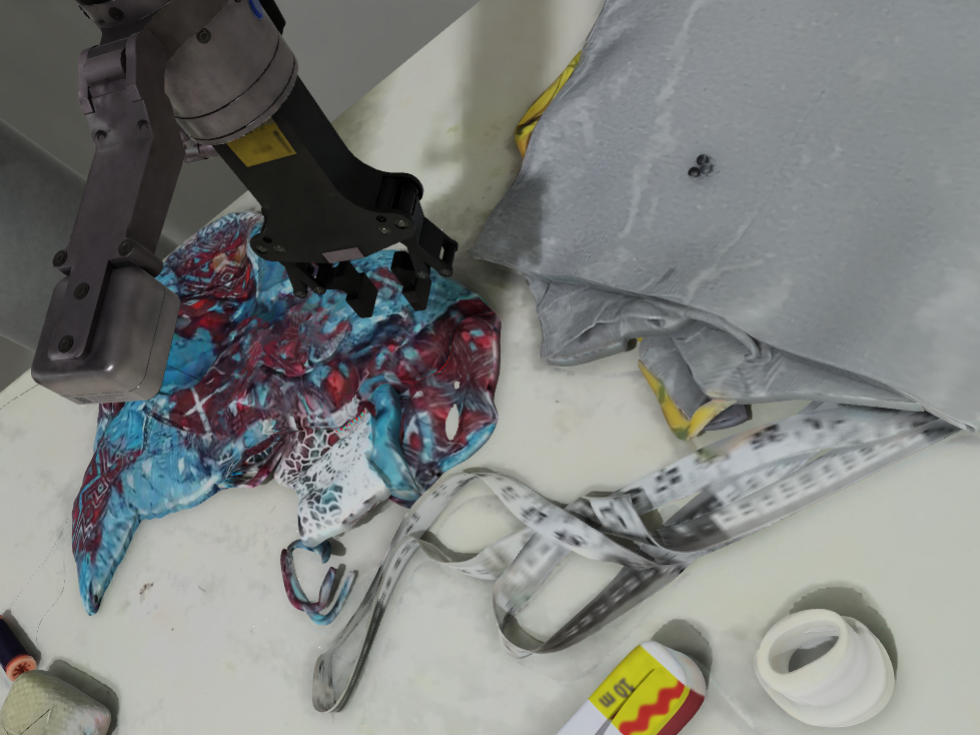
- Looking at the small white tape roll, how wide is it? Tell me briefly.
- roughly 5.6 centimeters
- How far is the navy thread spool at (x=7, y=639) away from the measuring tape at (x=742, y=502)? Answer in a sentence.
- They're about 51.8 centimeters apart.
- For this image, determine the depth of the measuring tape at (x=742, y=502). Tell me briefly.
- Around 48.4 centimeters.
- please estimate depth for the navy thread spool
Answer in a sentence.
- It's roughly 71.0 centimeters from the lens.
